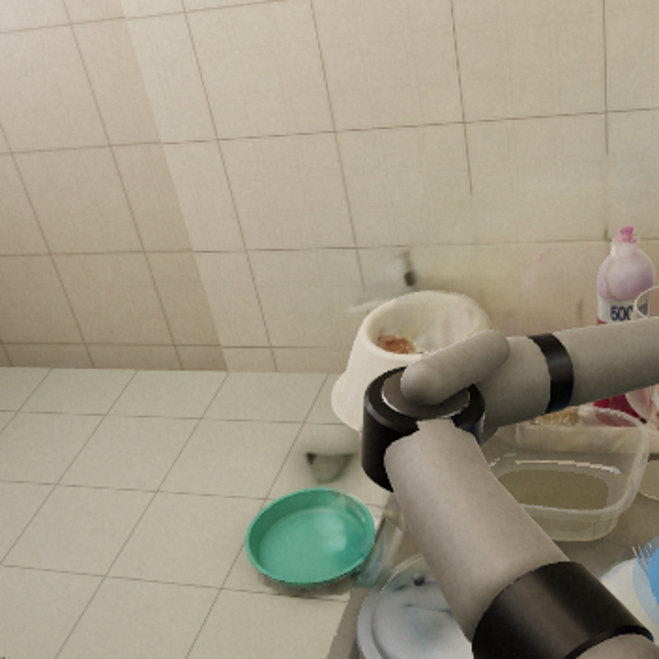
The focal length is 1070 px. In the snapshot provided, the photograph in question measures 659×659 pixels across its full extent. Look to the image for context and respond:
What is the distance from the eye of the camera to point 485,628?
61.0 centimetres

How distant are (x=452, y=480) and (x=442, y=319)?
0.717 m

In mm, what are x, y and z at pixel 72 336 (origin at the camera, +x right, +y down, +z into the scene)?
(-405, 12, 1683)

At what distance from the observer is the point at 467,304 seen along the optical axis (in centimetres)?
136.0

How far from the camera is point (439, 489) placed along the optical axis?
27.38 inches

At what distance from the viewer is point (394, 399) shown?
2.527 feet

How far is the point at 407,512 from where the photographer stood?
2.346 ft

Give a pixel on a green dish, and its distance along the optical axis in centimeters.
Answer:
(291, 551), 126.0 centimeters

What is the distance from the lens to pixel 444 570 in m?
0.659

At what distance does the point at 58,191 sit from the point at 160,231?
6.12 inches

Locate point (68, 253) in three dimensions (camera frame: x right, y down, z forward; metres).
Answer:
(-0.385, -0.109, 1.592)

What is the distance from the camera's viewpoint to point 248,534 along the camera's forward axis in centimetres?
126.3

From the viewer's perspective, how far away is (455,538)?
66.0 centimetres
